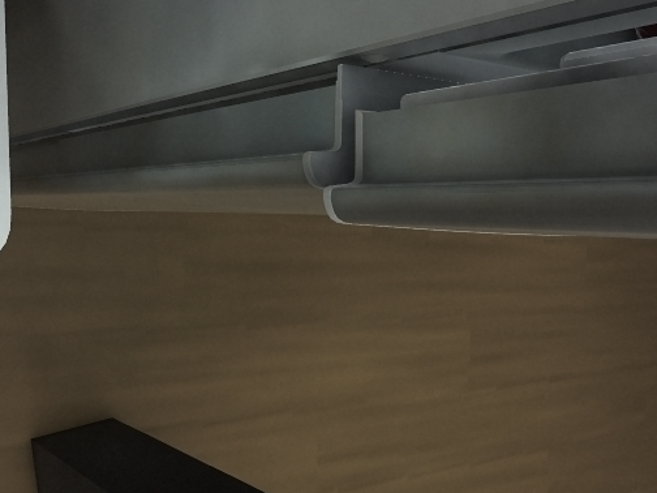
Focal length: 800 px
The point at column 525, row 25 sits 0.3 m from the camera.
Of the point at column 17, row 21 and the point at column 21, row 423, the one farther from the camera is the point at column 21, row 423.
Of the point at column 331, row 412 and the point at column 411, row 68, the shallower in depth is the point at column 411, row 68.
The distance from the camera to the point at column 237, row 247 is 1.5 m.
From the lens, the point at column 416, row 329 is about 1.8 m away.
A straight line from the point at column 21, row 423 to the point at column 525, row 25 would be 1.2 m long.
